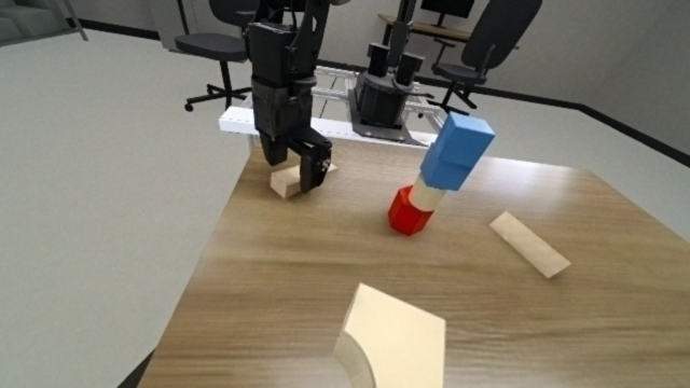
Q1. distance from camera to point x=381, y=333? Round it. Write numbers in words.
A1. six centimetres

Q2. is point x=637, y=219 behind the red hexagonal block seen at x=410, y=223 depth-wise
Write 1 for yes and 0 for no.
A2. 1

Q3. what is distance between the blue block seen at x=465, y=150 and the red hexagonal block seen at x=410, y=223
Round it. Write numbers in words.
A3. nine centimetres

